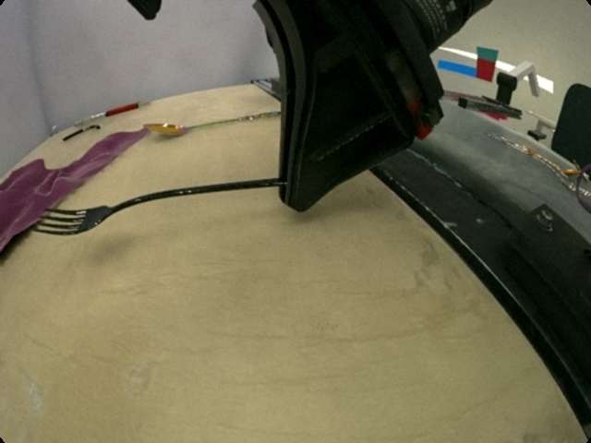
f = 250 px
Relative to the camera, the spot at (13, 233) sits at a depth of 0.127 m.
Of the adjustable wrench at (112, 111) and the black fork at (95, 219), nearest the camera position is the black fork.
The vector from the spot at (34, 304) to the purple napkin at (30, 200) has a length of 0.160 m.
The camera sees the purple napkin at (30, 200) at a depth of 0.164 m.
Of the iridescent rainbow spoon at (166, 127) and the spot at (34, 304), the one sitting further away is the iridescent rainbow spoon at (166, 127).
